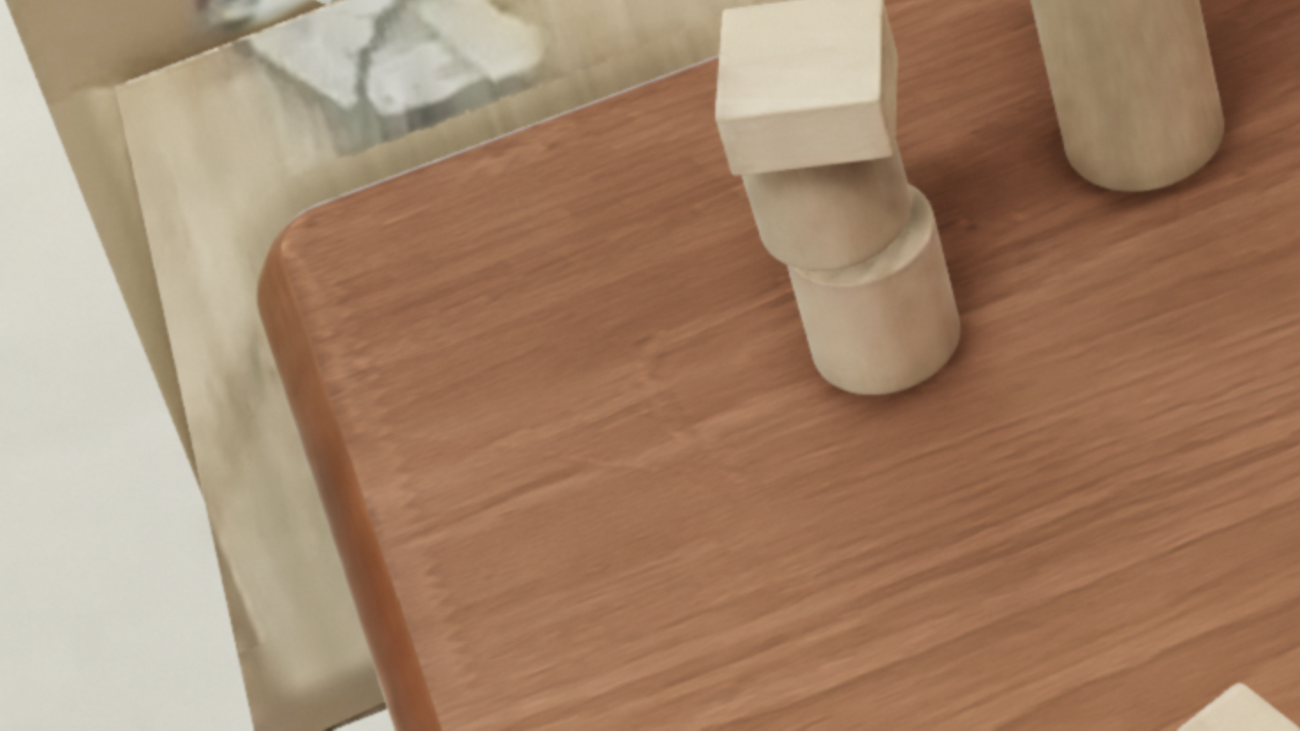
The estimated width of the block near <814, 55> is 0.033 m.
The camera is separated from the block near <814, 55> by 0.794 m.
